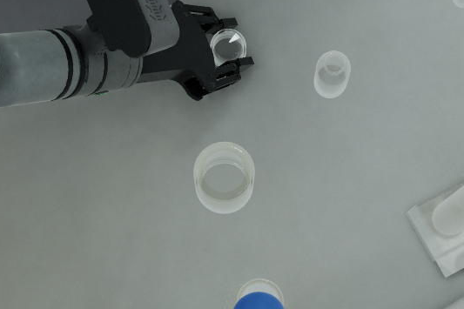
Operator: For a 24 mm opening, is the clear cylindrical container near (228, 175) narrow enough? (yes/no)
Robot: No
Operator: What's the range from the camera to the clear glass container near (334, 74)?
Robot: Around 1052 mm
